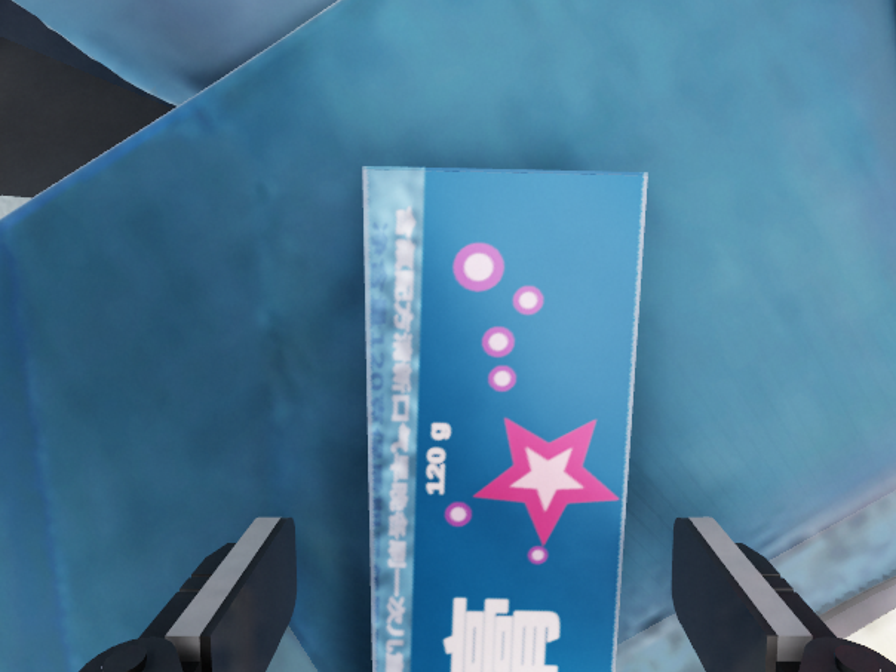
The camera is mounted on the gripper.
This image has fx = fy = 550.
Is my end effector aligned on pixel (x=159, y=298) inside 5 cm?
no

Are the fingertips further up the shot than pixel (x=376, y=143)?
no

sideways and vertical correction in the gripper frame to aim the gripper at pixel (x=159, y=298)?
8.1 cm to the left, 5.3 cm up

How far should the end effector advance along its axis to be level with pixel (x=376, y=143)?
2.0 cm

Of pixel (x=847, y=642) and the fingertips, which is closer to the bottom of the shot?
pixel (x=847, y=642)

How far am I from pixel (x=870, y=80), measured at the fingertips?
14.2 cm

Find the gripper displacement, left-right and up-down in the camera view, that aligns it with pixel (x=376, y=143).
2.6 cm to the left, 9.1 cm up

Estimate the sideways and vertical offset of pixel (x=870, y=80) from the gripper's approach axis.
9.3 cm to the right, 10.6 cm up

